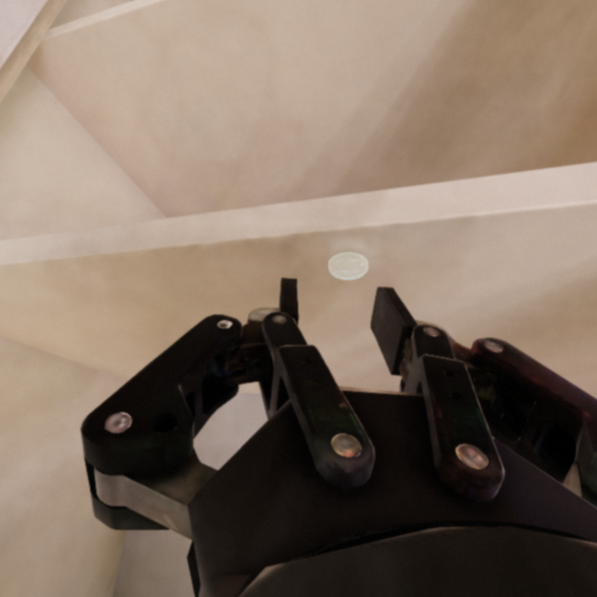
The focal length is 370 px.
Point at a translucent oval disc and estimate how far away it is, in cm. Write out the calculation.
Pixel: (350, 261)
Edge pixels: (328, 265), (367, 265)
Size in pixels = 367 - 328 = 39 px
Real size ≈ 1.9 cm
Depth = focal length * real size / size in pixels = 370 * 1.9 / 39 = 18.0 cm
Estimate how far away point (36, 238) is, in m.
0.225
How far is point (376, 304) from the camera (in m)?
0.169
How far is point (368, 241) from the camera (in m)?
0.170
